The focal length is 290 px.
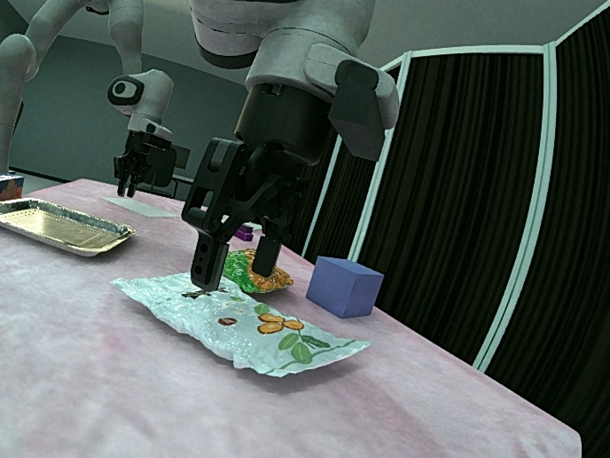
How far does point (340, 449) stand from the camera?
0.485ft

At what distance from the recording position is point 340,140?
140.8 cm

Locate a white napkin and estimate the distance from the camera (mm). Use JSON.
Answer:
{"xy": [140, 209], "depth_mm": 713}

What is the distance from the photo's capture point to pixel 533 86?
1.953ft

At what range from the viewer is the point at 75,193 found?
63.5 centimetres

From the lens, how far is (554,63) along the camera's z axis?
0.512 m

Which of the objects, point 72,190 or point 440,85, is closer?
point 72,190

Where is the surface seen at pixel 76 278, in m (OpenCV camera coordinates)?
(-0.247, 0.053, 0.243)

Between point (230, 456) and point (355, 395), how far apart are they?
0.128 m

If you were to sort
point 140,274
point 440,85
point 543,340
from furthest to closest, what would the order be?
point 440,85, point 543,340, point 140,274

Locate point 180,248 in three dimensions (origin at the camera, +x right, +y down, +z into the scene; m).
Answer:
(-0.227, 0.036, 0.495)

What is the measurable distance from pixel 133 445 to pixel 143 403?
0.035 metres

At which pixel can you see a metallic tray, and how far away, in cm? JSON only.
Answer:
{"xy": [42, 217], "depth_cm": 35.6}

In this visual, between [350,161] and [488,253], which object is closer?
[488,253]

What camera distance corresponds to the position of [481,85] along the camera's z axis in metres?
0.725

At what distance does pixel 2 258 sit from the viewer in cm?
19.3

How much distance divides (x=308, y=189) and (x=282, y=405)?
1.320 m

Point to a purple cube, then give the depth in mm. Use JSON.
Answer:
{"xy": [342, 277], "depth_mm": 403}

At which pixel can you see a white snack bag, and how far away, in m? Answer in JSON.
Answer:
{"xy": [239, 327], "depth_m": 0.218}

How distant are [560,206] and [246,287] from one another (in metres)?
0.674

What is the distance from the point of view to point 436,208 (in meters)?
0.811
